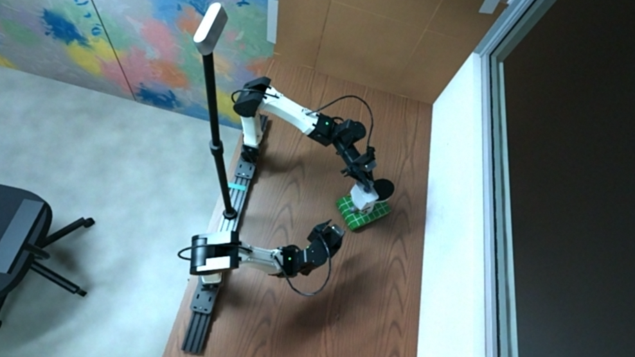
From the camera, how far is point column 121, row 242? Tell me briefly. About 1.99 meters.
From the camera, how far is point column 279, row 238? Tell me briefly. About 1.40 meters.
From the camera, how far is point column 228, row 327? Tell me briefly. About 1.24 meters.
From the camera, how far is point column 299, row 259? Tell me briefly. About 1.04 meters.
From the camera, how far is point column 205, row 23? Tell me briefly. About 0.56 meters.
